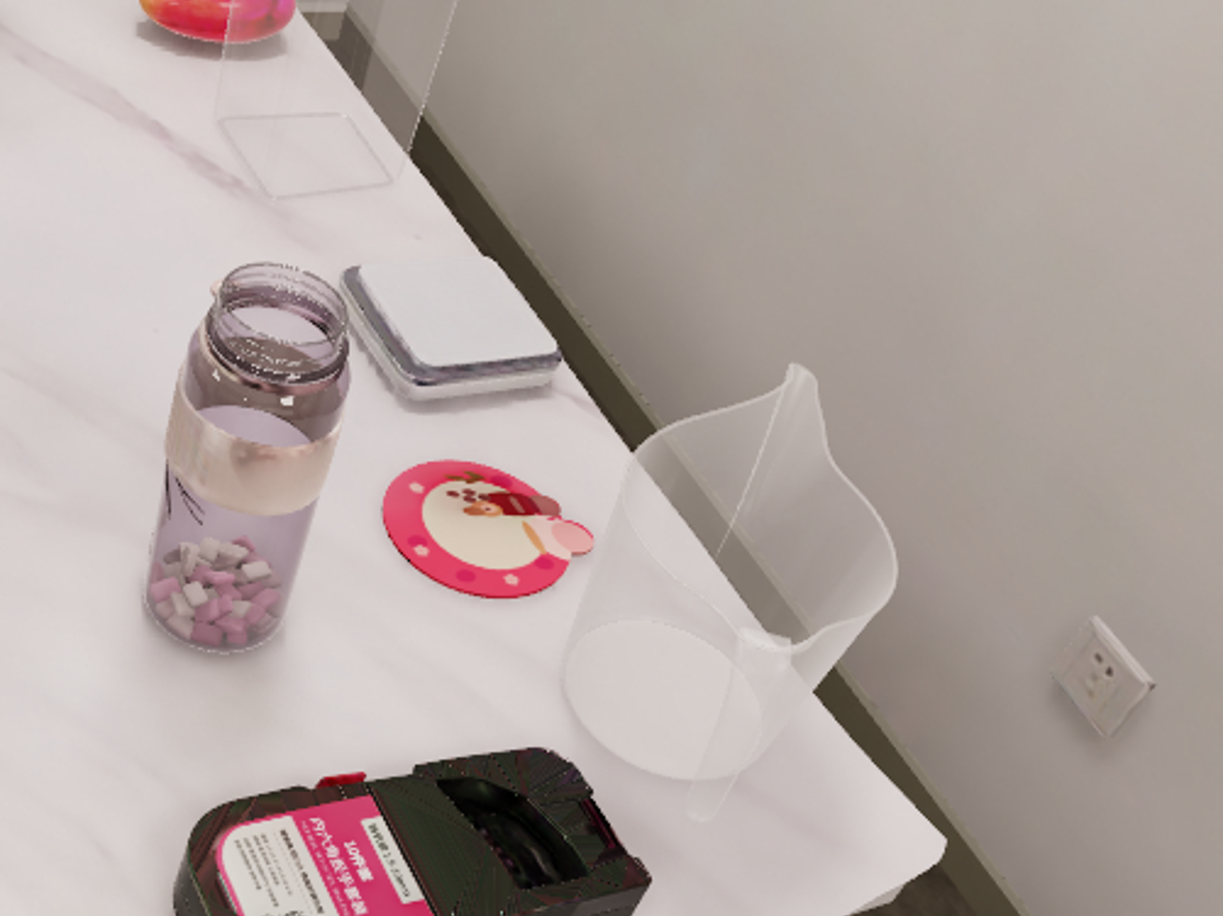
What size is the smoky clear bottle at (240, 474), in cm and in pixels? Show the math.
Physical span ≈ 20.5 cm
Edges: (197, 649), (293, 266)
Span in the image = √((293 - 197)² + (649 - 266)²) = 395 px
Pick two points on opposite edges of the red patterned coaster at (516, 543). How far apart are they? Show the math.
Physical span ≈ 11.6 cm
Edges: (388, 486), (563, 573)
Span in the image = √((563 - 388)² + (573 - 486)²) = 195 px
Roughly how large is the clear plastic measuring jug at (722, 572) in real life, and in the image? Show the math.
Physical span ≈ 20.2 cm
Edges: (591, 734), (827, 445)
Span in the image = √((827 - 591)² + (734 - 445)²) = 373 px
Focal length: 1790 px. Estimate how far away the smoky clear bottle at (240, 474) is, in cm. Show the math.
Depth = focal length · physical span / span in the image = 1790 · 20.5 / 395 = 92.9 cm
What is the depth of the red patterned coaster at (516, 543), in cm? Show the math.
Depth = focal length · physical span / span in the image = 1790 · 11.6 / 195 = 106.5 cm
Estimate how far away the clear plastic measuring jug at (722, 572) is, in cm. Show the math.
Depth = focal length · physical span / span in the image = 1790 · 20.2 / 373 = 96.9 cm
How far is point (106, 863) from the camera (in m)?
0.835
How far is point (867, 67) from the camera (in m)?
1.889
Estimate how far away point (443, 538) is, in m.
1.042
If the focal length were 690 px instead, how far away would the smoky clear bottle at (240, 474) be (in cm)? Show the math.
Depth = focal length · physical span / span in the image = 690 · 20.5 / 395 = 35.8 cm
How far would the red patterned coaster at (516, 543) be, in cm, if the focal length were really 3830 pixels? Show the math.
Depth = focal length · physical span / span in the image = 3830 · 11.6 / 195 = 227.8 cm
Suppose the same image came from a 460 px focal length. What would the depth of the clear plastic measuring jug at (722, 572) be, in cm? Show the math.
Depth = focal length · physical span / span in the image = 460 · 20.2 / 373 = 24.9 cm
